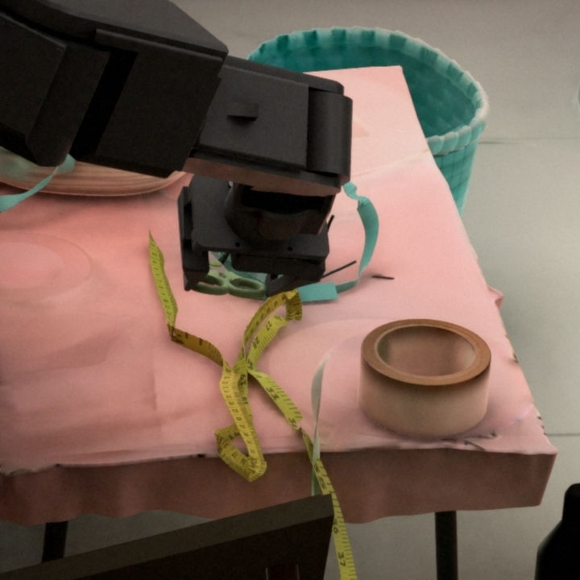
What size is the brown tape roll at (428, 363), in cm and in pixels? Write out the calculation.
Actual size ≈ 10.0 cm
Opposite edges: (359, 372), (488, 382)
Size in pixels = √((488 - 359)² + (382 - 372)²) = 129 px
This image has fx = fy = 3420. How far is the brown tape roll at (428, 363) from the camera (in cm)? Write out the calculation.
Depth = focal length · actual size / size in pixels = 3420 · 10.0 / 129 = 265.1 cm
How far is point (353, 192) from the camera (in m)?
2.850
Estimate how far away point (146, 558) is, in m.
2.272
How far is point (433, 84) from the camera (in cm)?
338.5
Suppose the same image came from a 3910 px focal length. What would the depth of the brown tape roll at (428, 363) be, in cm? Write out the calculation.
Depth = focal length · actual size / size in pixels = 3910 · 10.0 / 129 = 303.1 cm
